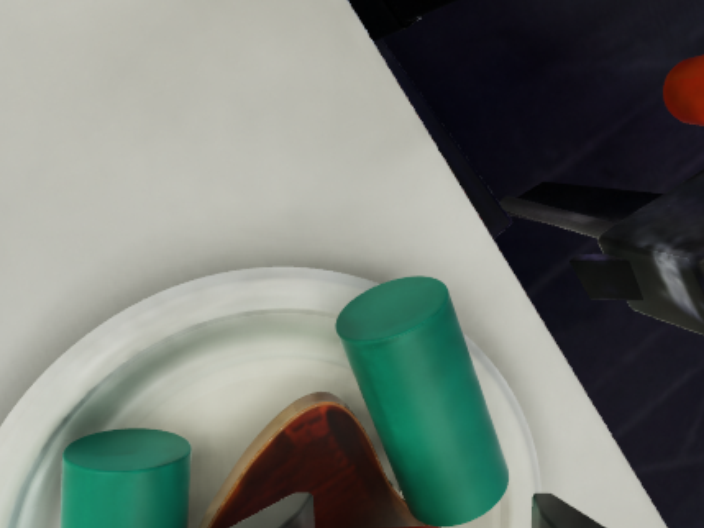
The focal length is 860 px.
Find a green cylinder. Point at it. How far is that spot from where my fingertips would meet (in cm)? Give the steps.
Where the fingertips would meet: pixel (423, 508), depth: about 18.2 cm
Green cylinder: pixel (386, 355), depth: about 20.2 cm
Forward = object depth - fingertip depth = 20.2 - 18.2 = 2.0 cm
Right of the fingertips: about -0.9 cm
Down from the fingertips: about -2.9 cm
Distance = sqrt(forward^2 + right^2 + down^2) = sqrt(2.0^2 + (-0.9)^2 + (-2.9)^2) = 3.6 cm
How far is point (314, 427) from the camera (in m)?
0.230
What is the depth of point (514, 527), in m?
0.249
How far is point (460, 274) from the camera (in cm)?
25.3
